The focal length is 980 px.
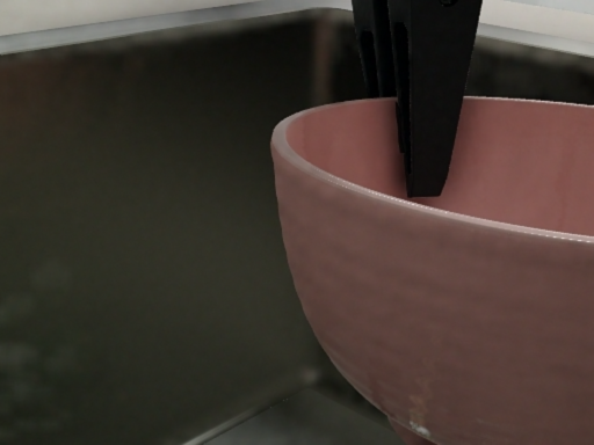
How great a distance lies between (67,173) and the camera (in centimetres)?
35.6

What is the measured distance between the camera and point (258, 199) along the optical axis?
1.434ft

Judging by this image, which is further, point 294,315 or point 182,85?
point 294,315

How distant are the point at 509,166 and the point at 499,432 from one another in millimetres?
130

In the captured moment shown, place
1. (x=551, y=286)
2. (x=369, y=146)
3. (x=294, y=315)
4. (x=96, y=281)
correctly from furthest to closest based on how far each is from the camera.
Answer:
(x=294, y=315) → (x=96, y=281) → (x=369, y=146) → (x=551, y=286)

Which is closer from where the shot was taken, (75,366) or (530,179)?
(530,179)

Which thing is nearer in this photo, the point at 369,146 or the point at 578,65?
the point at 369,146

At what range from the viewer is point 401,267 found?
190mm

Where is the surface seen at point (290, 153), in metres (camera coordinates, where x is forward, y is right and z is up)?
(0.219, -0.001, 0.015)

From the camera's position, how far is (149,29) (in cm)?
37.0

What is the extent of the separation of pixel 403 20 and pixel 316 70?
15.7 cm

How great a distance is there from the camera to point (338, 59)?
435 millimetres

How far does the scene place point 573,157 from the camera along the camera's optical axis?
0.308 meters

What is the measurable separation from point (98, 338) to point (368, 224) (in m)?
0.222

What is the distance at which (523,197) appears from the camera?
12.27 inches

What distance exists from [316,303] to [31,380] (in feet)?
0.616

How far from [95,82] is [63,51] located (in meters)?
0.018

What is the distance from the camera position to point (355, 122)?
28.8 centimetres

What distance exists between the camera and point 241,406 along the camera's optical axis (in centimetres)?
46.7

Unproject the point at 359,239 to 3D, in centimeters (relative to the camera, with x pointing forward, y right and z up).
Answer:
(19.7, 1.2, -0.3)

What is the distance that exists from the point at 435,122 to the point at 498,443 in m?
0.116

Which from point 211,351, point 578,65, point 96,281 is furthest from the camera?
point 211,351

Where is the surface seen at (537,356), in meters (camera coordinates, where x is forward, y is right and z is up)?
(0.184, 0.045, -0.025)
